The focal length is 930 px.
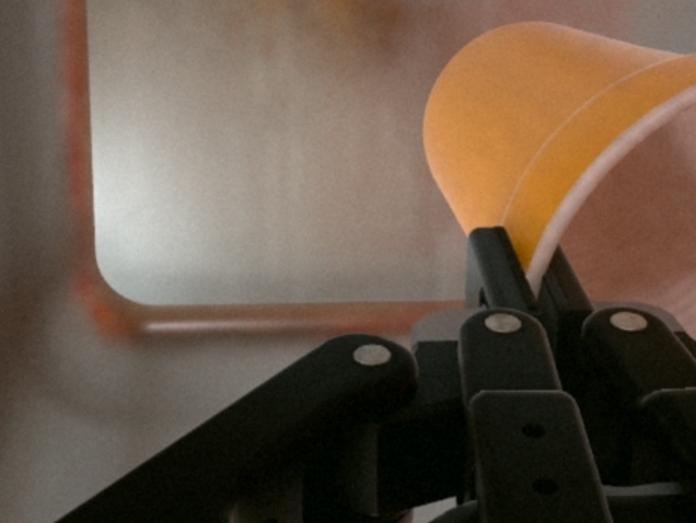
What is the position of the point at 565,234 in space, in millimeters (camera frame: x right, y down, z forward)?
(61, -8, 258)

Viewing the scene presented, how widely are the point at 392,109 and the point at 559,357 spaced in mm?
222

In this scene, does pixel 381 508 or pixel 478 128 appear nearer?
pixel 381 508

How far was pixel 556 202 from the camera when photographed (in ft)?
0.487

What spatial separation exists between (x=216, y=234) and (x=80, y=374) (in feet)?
0.234

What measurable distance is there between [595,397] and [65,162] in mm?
249

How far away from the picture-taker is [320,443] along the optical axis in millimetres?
110

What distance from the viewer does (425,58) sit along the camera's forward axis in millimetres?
341

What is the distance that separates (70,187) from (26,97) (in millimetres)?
42

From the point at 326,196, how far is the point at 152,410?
0.102m

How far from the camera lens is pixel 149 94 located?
1.079ft

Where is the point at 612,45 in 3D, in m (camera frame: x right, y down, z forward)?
(0.057, -0.047, 0.199)

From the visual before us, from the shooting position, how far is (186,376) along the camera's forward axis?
13.96 inches

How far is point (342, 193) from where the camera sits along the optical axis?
14.09 inches

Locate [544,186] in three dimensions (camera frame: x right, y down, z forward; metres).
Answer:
(0.033, -0.013, 0.155)

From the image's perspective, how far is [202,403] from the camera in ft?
1.131

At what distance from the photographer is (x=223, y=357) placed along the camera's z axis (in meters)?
0.363

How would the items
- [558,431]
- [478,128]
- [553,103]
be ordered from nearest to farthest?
[558,431] < [553,103] < [478,128]

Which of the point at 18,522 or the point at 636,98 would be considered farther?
the point at 18,522

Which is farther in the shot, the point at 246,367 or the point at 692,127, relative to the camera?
the point at 246,367

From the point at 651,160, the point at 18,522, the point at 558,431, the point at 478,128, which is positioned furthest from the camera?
the point at 18,522

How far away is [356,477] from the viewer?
0.123 meters

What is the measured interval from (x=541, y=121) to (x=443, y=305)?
0.213 metres
